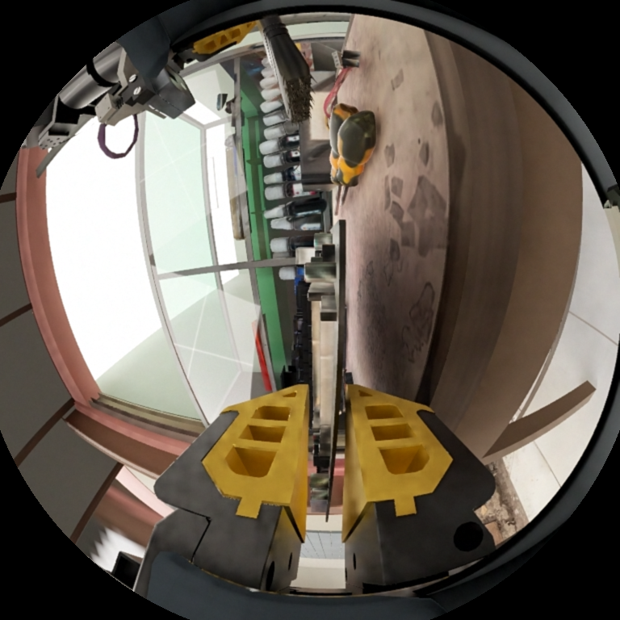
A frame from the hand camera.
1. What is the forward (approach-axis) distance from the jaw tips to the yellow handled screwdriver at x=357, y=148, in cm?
~11.3 centimetres
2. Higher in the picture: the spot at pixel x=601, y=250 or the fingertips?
The spot at pixel x=601, y=250
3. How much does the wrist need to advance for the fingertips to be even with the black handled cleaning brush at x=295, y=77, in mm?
~43 millimetres
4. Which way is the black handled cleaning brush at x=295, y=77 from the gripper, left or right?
Left
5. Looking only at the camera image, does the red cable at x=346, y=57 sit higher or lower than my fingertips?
Higher
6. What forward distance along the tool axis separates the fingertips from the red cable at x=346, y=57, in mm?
~103 millimetres
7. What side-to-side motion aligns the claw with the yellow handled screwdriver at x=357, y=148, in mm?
Right: 22 millimetres
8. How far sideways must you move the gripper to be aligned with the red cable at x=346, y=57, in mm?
Right: 15 millimetres
